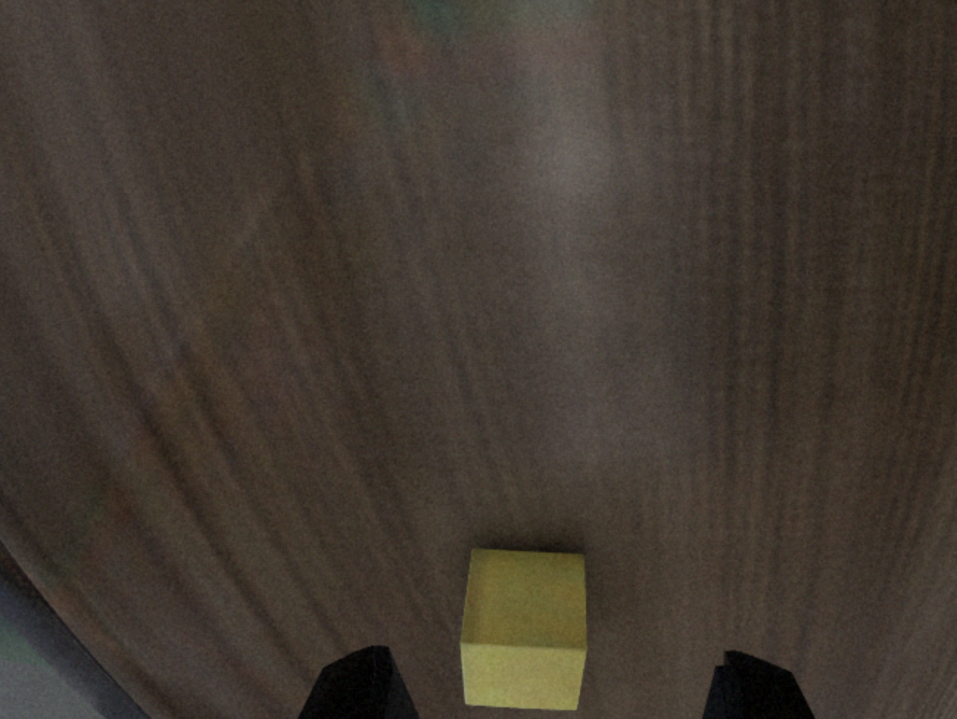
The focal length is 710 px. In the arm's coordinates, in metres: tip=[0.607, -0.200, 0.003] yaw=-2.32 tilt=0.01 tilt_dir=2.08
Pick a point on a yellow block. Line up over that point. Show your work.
Yellow block: pixel (542, 618)
Spot straight below the gripper: (559, 465)
Error right in the image ≈ -0.004 m
Error up in the image ≈ -0.030 m
Image right, in the arm's axes = (cos(yaw), sin(yaw)) = (cos(-2.32), sin(-2.32)) = (-0.681, -0.732)
Image up, in the arm's axes = (-sin(yaw), cos(yaw)) = (0.732, -0.681)
Move = error right × image right + error up × image up = -0.004 × (-0.681, -0.732) + (-0.030) × (0.732, -0.681) = (-0.019, 0.023) m
Goal = tip + move = (0.607, -0.200) + (-0.019, 0.023) = (0.588, -0.177) m
Distance to move = √((-0.019)² + 0.023²) = 0.030 m
Lined up before moving (within 0.02 m)? 0.030 ≥ 0.02, so no
